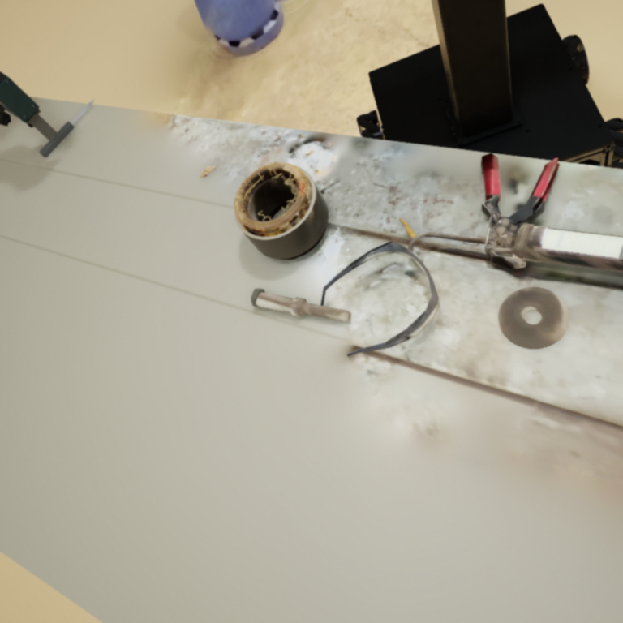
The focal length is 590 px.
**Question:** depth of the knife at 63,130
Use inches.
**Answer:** 52.6

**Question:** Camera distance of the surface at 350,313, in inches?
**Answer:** 35.3

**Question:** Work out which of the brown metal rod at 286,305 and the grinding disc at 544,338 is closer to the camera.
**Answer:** grinding disc

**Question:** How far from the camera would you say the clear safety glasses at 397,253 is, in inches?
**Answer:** 35.0

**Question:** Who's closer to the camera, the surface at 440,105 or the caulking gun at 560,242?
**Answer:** caulking gun at 560,242

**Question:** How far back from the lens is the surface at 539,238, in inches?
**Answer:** 31.2

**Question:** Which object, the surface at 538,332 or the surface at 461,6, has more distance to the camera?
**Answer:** surface at 461,6

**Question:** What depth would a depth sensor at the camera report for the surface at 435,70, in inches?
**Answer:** 70.2

